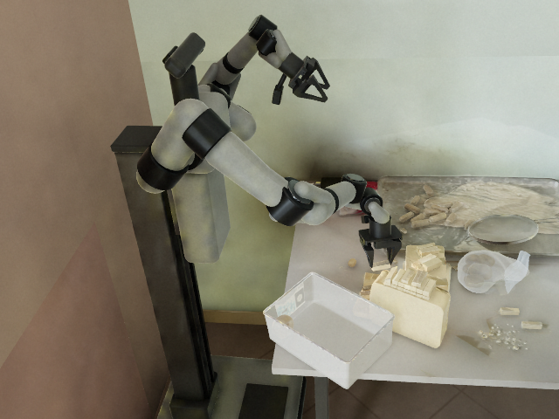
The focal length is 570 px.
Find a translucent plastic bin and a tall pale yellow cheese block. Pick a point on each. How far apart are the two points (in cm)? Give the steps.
Translucent plastic bin: at (354, 339), depth ≈ 144.4 cm
Tall pale yellow cheese block: at (411, 322), depth ≈ 140.9 cm
Gap in the image plane ≈ 14.5 cm
Depth gap = 144.4 - 140.9 = 3.5 cm
Total distance = √(gap in the image plane² + depth gap²) = √(14.5² + 3.5²) = 14.9 cm
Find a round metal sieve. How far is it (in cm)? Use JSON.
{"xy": [518, 231], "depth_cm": 173.5}
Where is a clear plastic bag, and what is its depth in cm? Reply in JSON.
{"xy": [486, 273], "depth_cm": 153.2}
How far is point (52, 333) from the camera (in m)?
1.380
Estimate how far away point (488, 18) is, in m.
1.707
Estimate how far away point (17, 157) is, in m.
1.220
